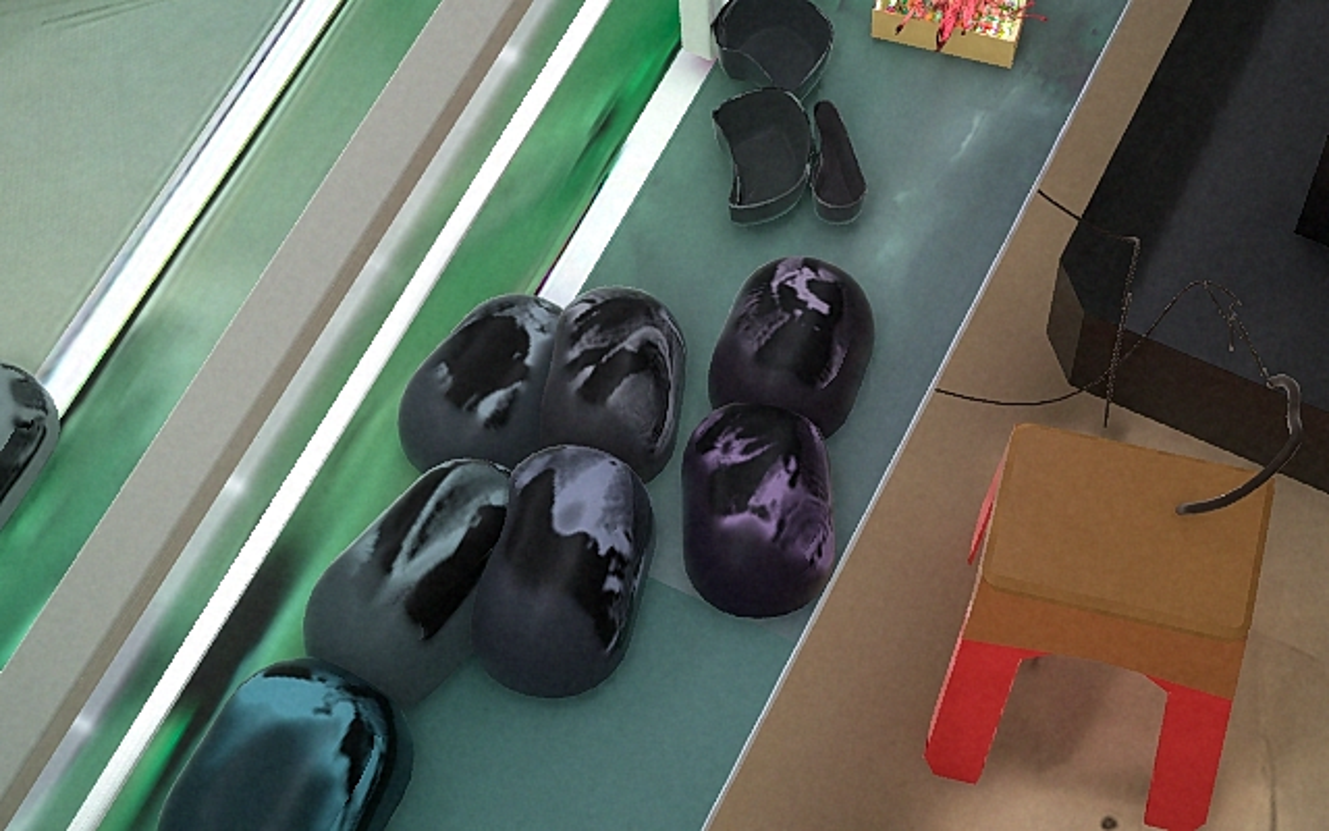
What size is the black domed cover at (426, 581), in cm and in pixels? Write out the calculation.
Physical size: about 23.4 cm
Edge pixels: (342, 666), (508, 500)
Size in the image = sqrt((508 - 342)^2 + (666 - 500)^2) = 235 px
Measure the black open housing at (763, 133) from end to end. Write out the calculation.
Physical size: about 14.9 cm
Edge pixels: (755, 89), (778, 215)
Size in the image = sqrt((778 - 755)^2 + (215 - 89)^2) = 128 px
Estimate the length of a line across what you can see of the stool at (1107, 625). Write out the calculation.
Physical size: about 31.6 cm
Edge pixels: (972, 595), (1243, 657)
Size in the image = sqrt((1243 - 972)^2 + (657 - 595)^2) = 278 px
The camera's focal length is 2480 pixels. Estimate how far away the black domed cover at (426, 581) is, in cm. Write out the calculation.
Distance = focal length * physical size / size in the image = 2480 * 23.4 / 235 = 246.9 cm
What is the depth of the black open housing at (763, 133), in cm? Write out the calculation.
Distance = focal length * physical size / size in the image = 2480 * 14.9 / 128 = 288.7 cm
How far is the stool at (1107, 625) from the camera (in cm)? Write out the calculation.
Distance = focal length * physical size / size in the image = 2480 * 31.6 / 278 = 281.9 cm
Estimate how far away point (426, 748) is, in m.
2.505
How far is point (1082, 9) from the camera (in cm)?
287.0
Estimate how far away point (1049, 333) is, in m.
3.455
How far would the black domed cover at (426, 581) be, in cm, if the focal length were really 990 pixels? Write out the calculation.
Distance = focal length * physical size / size in the image = 990 * 23.4 / 235 = 98.6 cm
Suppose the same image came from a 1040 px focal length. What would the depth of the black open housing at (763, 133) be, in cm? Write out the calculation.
Distance = focal length * physical size / size in the image = 1040 * 14.9 / 128 = 121.1 cm
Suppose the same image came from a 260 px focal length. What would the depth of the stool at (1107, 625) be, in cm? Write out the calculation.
Distance = focal length * physical size / size in the image = 260 * 31.6 / 278 = 29.6 cm
